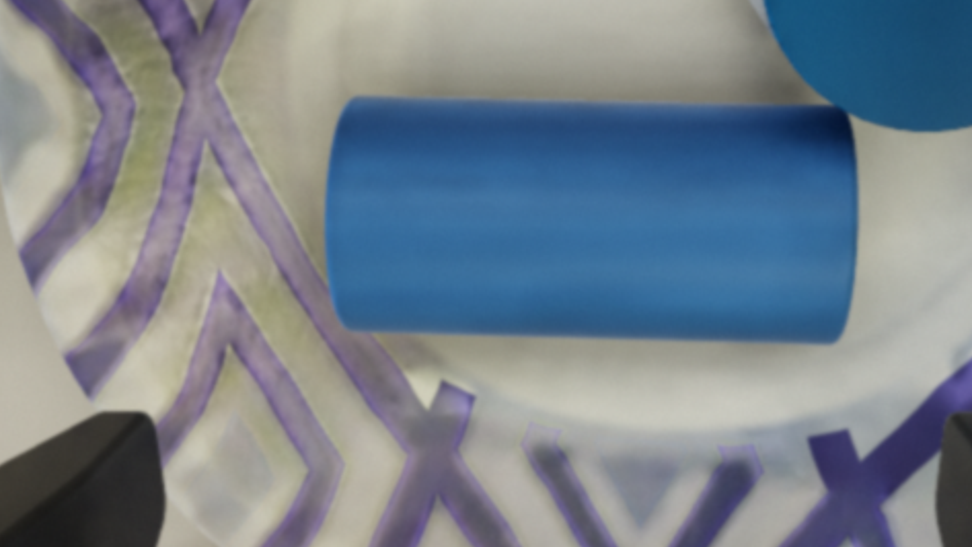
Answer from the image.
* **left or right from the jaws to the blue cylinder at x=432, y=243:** Left.
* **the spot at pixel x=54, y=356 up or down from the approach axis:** Down.
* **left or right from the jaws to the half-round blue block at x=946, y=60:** Right.
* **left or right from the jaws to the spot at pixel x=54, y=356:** Left.
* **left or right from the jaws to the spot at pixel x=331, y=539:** Left.
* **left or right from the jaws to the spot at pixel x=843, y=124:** Right.
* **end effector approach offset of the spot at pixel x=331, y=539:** 0.036 m.
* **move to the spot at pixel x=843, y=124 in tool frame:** 0.033 m to the right, 0.015 m up, 0.049 m forward.
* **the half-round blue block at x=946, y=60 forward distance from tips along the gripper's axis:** 0.037 m.
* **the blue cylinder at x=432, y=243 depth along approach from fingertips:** 0.040 m.
